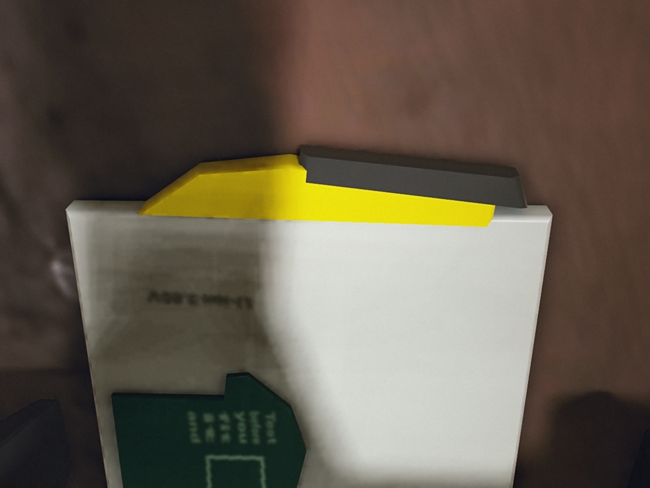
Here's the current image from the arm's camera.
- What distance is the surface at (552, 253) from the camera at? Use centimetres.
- 10.9 centimetres
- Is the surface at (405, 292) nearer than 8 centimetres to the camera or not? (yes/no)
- no
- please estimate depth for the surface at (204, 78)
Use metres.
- 0.099 metres
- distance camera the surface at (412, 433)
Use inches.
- 4.6 inches
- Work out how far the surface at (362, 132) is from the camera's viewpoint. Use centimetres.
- 10.2 centimetres
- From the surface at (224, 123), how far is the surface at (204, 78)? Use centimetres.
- 0.7 centimetres
